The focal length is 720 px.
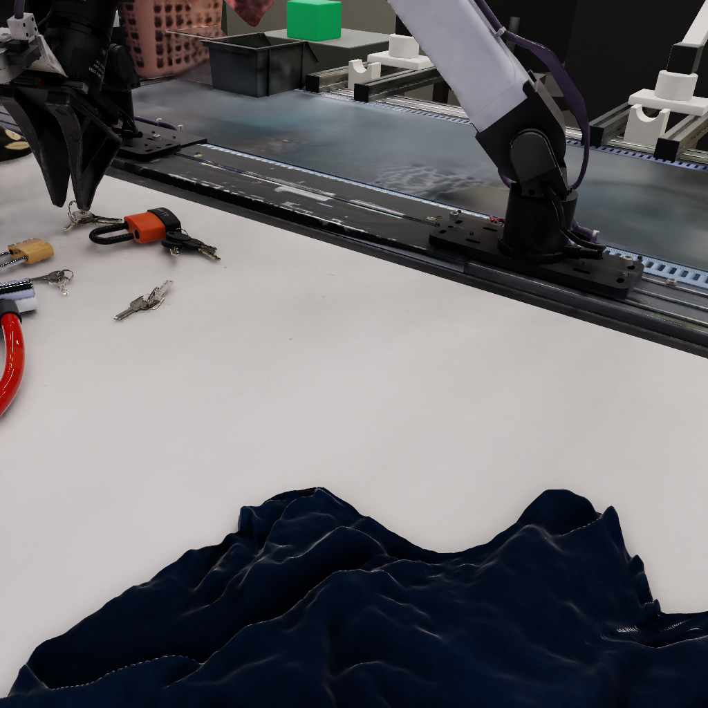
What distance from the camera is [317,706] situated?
26.7cm

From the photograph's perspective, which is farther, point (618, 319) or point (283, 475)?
point (618, 319)

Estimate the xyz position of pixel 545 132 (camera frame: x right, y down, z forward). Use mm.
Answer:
(163, -189, 613)

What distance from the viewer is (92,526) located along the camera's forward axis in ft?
1.25

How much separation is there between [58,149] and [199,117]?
0.46m

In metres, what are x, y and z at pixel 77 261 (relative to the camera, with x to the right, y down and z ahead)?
(-0.256, -0.085, 0.663)

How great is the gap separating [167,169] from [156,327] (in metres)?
0.41

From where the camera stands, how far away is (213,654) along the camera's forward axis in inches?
11.50

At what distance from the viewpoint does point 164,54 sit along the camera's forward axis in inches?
53.69

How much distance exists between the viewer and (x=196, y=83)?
4.412ft

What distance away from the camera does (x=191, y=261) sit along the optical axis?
67.4 centimetres

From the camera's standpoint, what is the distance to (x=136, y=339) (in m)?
0.55

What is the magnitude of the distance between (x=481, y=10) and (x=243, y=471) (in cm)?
43.6

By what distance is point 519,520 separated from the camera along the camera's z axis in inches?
15.08

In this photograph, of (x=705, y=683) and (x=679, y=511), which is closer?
(x=705, y=683)

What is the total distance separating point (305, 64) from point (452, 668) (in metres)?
1.24

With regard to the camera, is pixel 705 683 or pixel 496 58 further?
pixel 496 58
